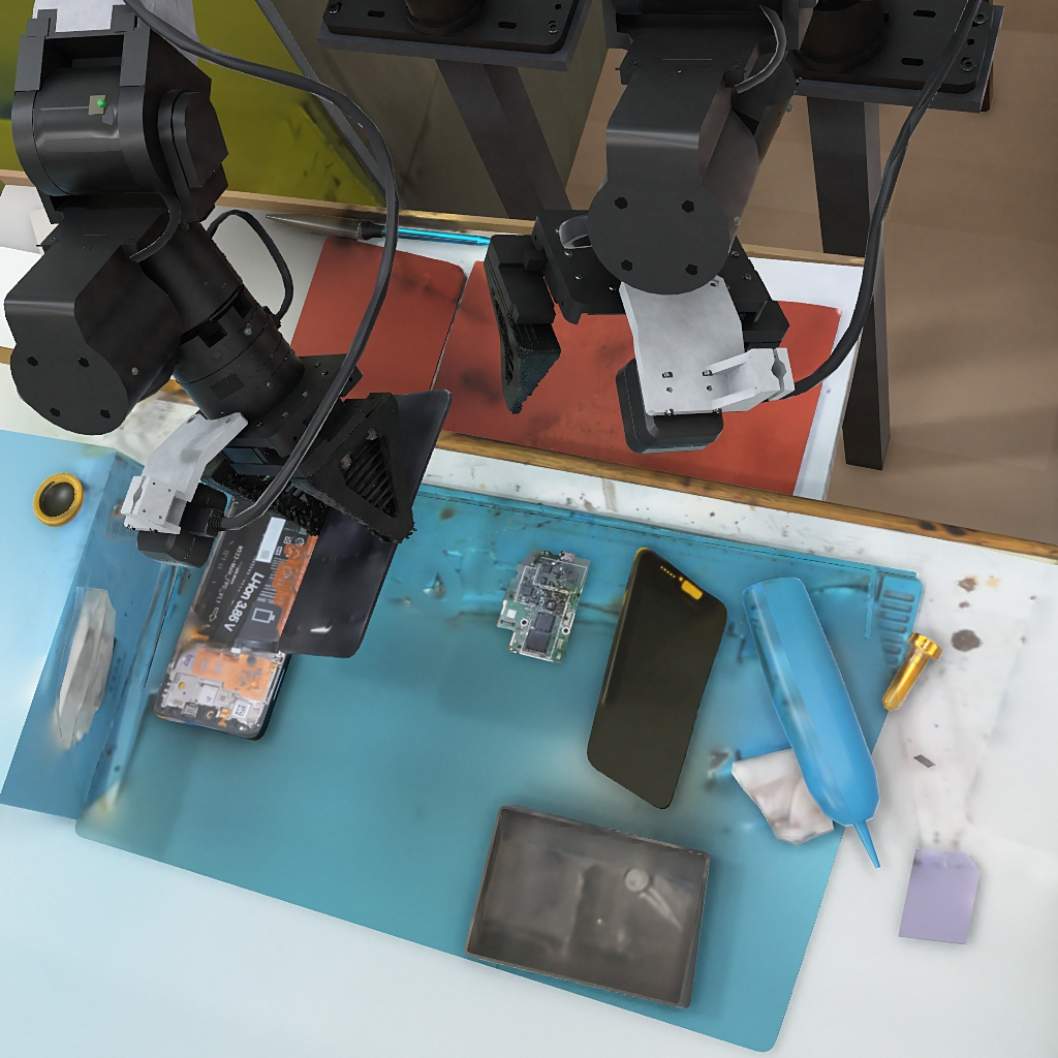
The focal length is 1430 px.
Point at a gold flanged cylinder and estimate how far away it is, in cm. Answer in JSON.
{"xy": [898, 695], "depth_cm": 78.1}
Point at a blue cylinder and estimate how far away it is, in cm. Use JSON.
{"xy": [814, 683], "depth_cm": 76.7}
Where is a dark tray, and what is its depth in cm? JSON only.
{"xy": [597, 910], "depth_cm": 78.8}
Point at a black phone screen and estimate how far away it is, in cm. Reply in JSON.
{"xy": [664, 644], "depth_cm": 82.9}
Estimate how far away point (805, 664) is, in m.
0.772
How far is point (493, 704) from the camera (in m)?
0.846
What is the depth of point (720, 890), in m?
0.777
